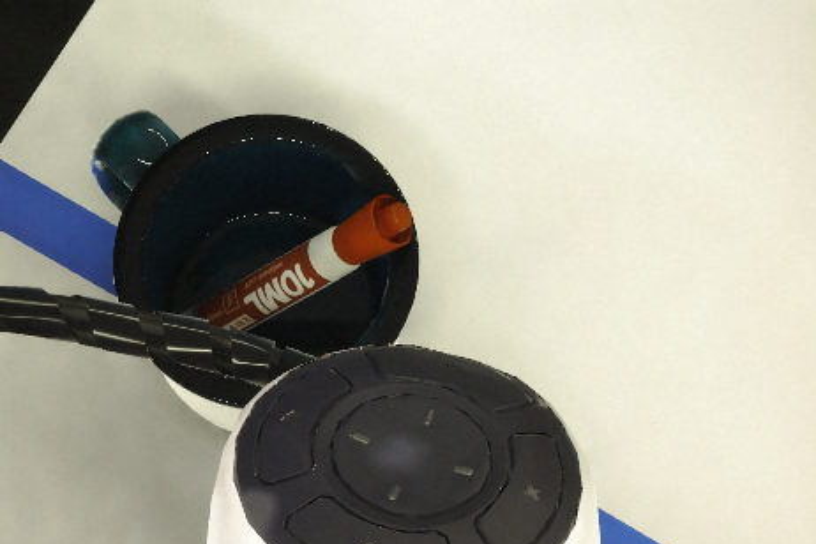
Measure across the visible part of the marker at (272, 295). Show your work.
Real span ≈ 1.6 cm
Opposite edges: (258, 270), (281, 310)
Span in pixels = √((281 − 258)² + (310 − 270)²) = 46 px
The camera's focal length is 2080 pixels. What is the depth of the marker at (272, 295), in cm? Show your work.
Depth = focal length × real span ÷ span in pixels = 2080 × 1.6 ÷ 46 = 72.3 cm
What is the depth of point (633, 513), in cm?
78.7
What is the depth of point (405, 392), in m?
0.41
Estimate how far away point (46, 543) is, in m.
0.77
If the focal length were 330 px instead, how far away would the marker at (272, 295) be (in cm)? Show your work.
Depth = focal length × real span ÷ span in pixels = 330 × 1.6 ÷ 46 = 11.5 cm
